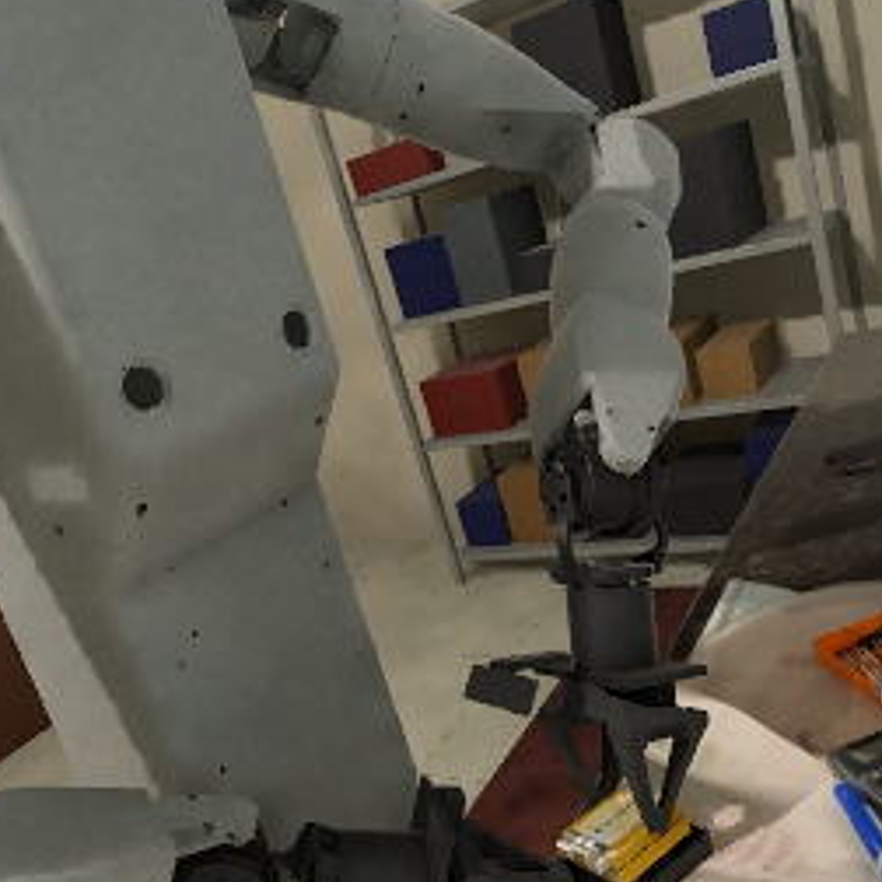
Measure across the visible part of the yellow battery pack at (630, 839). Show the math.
Actual size ≈ 5.0 cm
Edge pixels: (601, 805), (651, 864)
Size in pixels = √((651 - 601)² + (864 - 805)²) = 77 px
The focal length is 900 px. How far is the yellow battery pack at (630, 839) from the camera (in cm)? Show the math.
Depth = focal length · actual size / size in pixels = 900 · 5.0 / 77 = 58.4 cm
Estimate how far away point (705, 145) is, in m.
2.195
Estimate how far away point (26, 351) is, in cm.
47.7
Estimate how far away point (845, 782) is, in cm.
58.9
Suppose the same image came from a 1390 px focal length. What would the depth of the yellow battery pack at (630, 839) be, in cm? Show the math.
Depth = focal length · actual size / size in pixels = 1390 · 5.0 / 77 = 90.3 cm
